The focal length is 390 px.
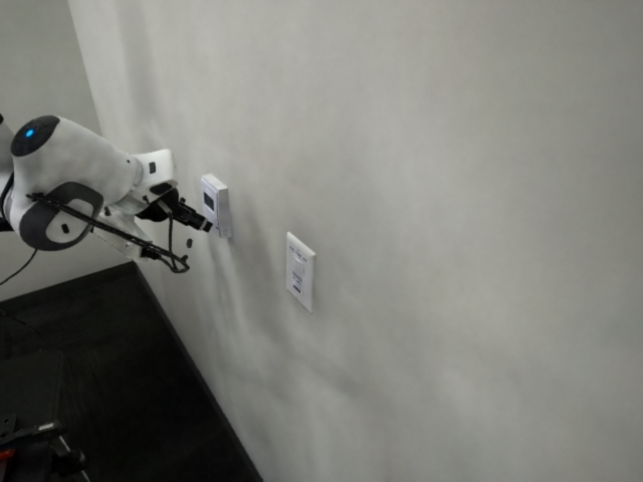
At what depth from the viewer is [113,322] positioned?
1.932 m

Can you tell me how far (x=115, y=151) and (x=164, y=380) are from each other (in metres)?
1.383

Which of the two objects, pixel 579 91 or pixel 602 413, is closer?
pixel 579 91

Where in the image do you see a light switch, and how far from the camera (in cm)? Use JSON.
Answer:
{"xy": [295, 256], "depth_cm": 61.1}

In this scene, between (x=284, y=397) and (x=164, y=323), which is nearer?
(x=284, y=397)

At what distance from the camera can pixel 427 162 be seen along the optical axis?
14.16 inches

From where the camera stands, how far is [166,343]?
6.040 feet

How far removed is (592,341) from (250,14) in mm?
534

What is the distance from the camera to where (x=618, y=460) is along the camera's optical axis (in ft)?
0.981

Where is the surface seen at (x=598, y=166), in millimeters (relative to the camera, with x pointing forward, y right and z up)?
(251, 179, 48)

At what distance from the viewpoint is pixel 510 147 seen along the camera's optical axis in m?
0.293

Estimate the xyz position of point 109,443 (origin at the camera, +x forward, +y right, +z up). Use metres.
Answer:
(1.440, -0.788, -0.750)

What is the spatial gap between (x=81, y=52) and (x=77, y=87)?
146 millimetres

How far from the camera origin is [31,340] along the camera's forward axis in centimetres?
181.0

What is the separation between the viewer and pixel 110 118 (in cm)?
153.4

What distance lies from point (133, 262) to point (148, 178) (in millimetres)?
1795

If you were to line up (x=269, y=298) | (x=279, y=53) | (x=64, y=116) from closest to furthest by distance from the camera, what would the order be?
1. (x=279, y=53)
2. (x=269, y=298)
3. (x=64, y=116)

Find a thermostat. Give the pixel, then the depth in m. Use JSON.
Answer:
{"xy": [220, 205], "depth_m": 0.778}

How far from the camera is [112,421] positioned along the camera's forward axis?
1511mm
